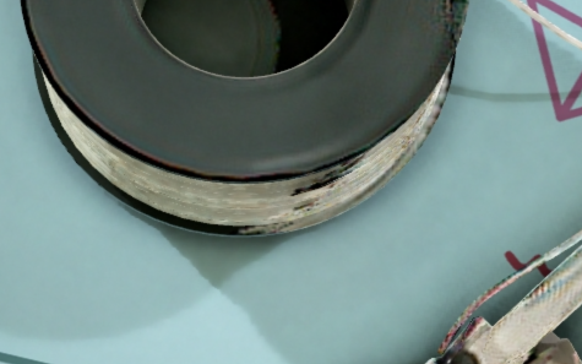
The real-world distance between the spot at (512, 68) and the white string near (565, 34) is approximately 19 millimeters.
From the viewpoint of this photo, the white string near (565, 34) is 586 millimeters away.
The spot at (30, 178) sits 591 millimeters from the camera.
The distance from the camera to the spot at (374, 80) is 557 millimeters.
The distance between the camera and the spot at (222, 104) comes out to 554 millimeters.
